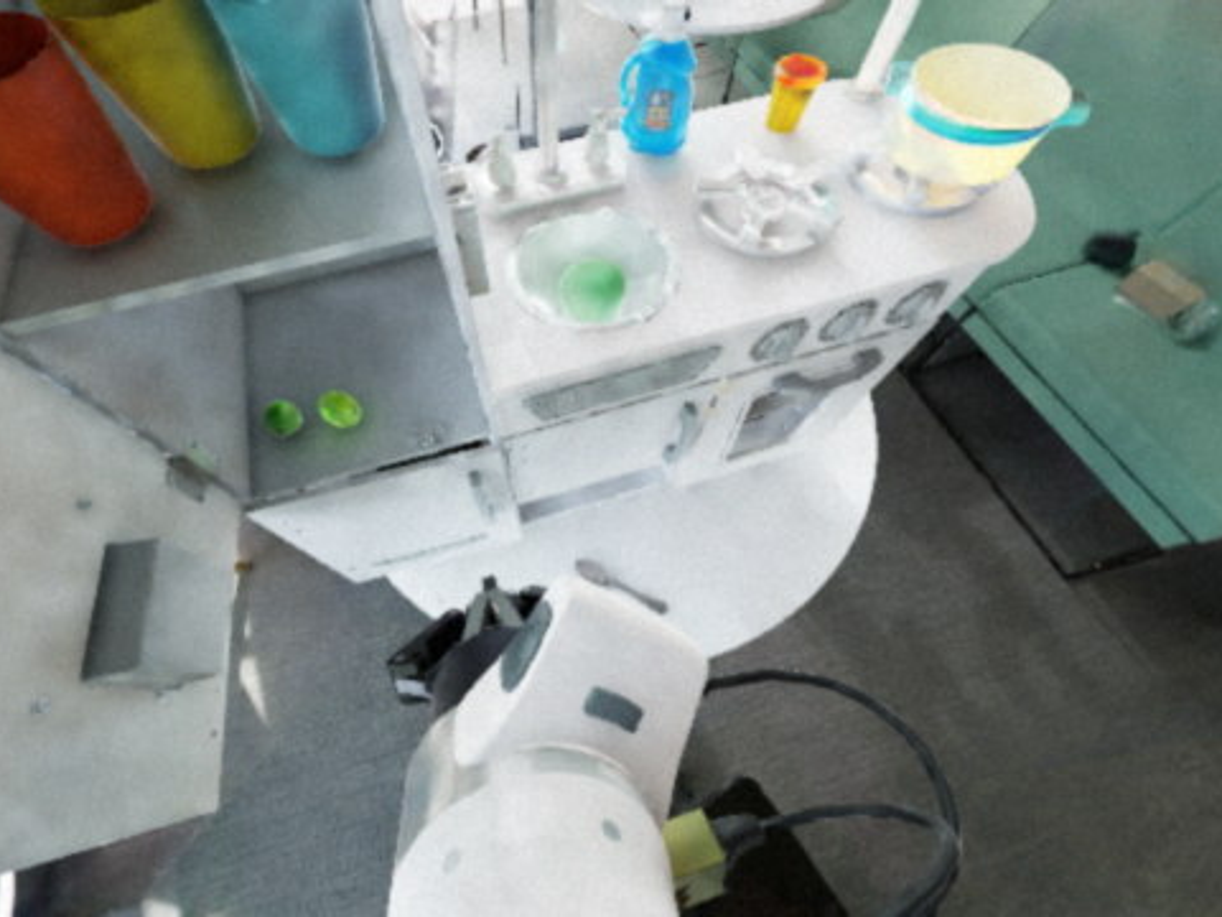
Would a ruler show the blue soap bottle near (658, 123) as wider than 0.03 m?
Yes.
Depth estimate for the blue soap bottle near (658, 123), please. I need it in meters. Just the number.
0.515
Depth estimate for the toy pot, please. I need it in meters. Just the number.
0.437
